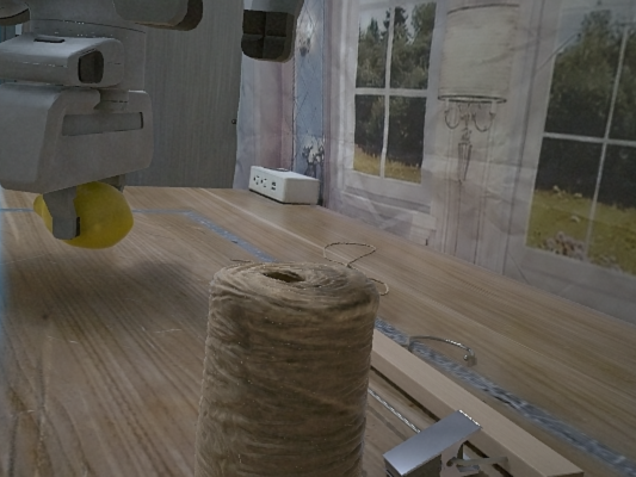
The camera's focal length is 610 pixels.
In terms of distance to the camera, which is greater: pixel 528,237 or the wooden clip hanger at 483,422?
Pixel 528,237
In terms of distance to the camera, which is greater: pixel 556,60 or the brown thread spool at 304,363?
Pixel 556,60
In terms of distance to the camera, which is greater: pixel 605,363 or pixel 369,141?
Pixel 369,141
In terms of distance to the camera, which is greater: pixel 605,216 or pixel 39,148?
Pixel 605,216
